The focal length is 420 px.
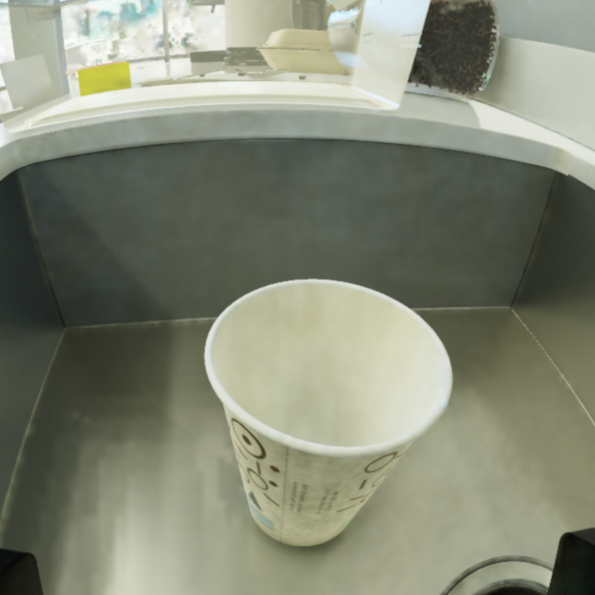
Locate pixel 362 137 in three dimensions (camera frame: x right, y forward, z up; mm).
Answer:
(45, 267, 108)

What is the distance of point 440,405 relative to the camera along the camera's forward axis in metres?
0.13

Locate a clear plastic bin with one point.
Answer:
(130, 55)

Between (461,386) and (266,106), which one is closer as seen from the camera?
(266,106)

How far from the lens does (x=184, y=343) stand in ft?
1.00

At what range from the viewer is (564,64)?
0.35 metres

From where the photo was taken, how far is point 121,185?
0.26 m

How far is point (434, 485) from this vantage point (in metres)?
0.22

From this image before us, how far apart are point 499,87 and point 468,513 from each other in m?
0.52

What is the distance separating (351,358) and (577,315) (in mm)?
224

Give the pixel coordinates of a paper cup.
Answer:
[359, 367]

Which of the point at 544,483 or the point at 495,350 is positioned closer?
the point at 544,483

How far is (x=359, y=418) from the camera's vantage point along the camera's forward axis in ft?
0.67

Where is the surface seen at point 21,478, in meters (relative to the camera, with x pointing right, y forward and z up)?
(-0.165, 0.192, -0.105)

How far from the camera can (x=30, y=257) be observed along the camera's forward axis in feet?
0.83

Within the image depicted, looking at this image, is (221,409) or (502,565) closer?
(502,565)

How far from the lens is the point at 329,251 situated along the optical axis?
0.32 meters

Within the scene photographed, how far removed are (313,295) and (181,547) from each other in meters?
0.14

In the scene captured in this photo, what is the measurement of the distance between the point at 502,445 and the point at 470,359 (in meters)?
0.08
